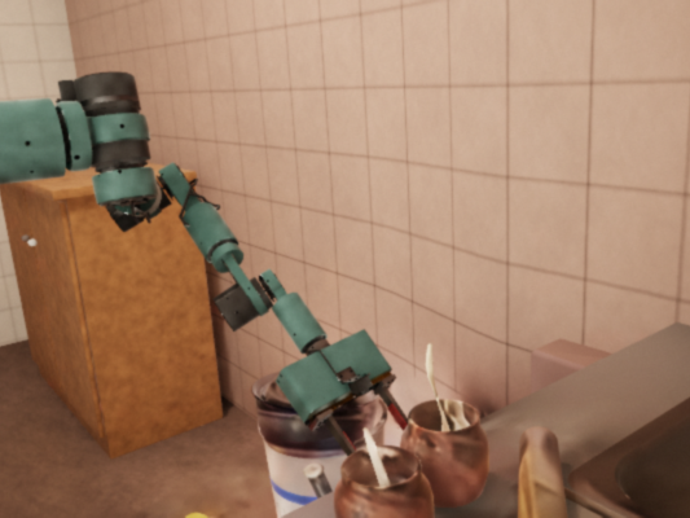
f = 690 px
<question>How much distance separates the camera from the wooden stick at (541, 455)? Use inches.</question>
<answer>25.0</answer>
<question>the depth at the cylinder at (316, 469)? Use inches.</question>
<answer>46.7</answer>
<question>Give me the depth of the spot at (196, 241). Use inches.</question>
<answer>44.0</answer>
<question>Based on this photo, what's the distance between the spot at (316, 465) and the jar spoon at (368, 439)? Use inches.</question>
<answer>28.4</answer>
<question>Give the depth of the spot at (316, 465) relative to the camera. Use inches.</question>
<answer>47.0</answer>
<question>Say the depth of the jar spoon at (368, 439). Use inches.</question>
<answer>20.1</answer>
